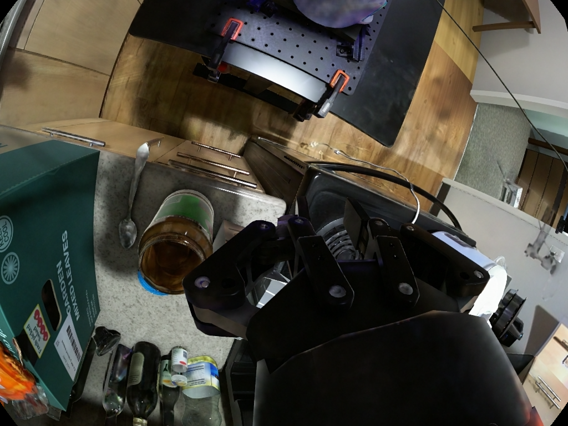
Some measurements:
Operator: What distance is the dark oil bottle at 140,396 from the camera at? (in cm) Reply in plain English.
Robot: In this image, the depth of the dark oil bottle at 140,396 is roughly 35.3cm.
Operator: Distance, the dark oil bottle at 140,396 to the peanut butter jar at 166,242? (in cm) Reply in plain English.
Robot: The dark oil bottle at 140,396 and the peanut butter jar at 166,242 sit about 40.6cm from each other.
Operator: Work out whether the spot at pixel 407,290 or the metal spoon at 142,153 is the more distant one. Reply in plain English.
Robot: Given the spot at pixel 407,290 and the metal spoon at 142,153, the farther one from the lens is the metal spoon at 142,153.
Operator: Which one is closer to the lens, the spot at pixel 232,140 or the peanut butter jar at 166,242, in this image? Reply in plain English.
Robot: Of the two, the spot at pixel 232,140 and the peanut butter jar at 166,242, the one nearest the camera is the peanut butter jar at 166,242.
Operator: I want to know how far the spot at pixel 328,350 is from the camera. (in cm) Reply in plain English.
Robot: The spot at pixel 328,350 sits 3.9cm from the camera.
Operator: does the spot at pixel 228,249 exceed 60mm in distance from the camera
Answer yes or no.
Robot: Yes
